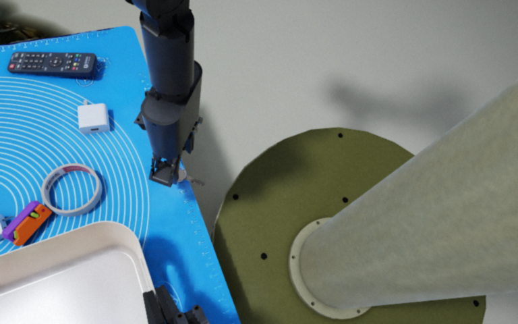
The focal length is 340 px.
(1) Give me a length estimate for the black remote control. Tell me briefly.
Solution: Judging from the image, the black remote control is about 16.0 cm long.
